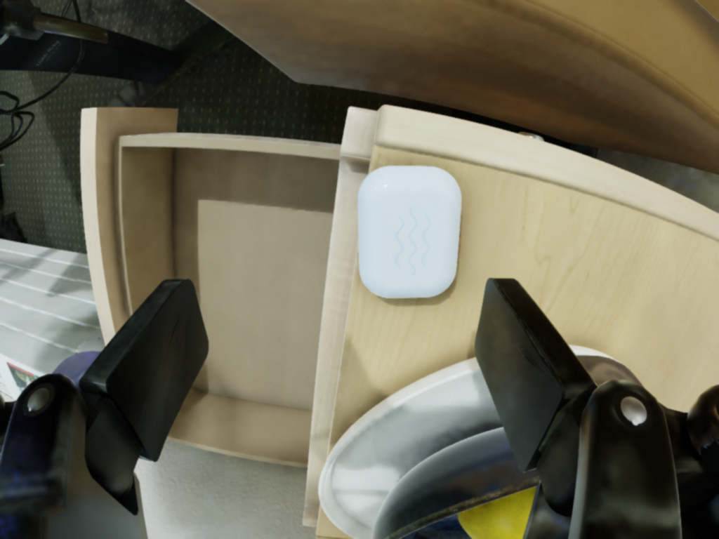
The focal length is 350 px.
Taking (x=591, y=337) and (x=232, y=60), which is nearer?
(x=591, y=337)

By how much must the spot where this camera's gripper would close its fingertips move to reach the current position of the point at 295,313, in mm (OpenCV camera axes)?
(-65, 41, 295)

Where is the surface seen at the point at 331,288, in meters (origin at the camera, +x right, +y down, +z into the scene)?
(-0.017, 0.011, 0.210)

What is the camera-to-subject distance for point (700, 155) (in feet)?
0.938

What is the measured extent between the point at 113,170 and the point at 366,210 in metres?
0.230

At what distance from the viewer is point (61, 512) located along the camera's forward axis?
20 mm

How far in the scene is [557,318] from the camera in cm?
18.4

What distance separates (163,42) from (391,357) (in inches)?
39.22

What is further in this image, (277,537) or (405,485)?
(277,537)

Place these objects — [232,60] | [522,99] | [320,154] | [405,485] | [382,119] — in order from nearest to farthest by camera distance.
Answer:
[382,119] → [405,485] → [320,154] → [522,99] → [232,60]

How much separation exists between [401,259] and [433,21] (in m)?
0.190

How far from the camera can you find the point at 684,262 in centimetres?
16.9

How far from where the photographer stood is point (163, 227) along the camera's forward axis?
0.323 metres

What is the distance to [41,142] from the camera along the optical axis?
779 mm

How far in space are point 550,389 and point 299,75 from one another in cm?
67.6

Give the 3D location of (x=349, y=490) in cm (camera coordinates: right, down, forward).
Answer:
(-0.8, 17.0, 23.4)

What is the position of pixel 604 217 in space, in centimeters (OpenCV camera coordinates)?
(13.4, -2.9, 16.0)

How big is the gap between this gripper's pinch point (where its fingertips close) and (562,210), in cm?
13.7

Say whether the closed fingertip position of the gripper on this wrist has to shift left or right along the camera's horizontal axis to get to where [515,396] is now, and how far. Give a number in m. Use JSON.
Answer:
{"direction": "right", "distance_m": 0.033}

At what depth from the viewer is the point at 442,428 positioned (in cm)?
20.5

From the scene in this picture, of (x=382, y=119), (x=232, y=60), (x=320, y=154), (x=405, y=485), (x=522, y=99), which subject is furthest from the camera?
(x=232, y=60)

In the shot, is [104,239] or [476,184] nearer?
[476,184]

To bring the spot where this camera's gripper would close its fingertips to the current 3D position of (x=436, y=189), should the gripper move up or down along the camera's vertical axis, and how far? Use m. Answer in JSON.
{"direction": "up", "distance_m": 0.039}

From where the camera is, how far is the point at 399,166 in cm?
14.1

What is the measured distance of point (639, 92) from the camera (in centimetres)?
20.3

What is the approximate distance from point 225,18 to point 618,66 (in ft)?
1.041

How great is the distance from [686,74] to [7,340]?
0.943 metres
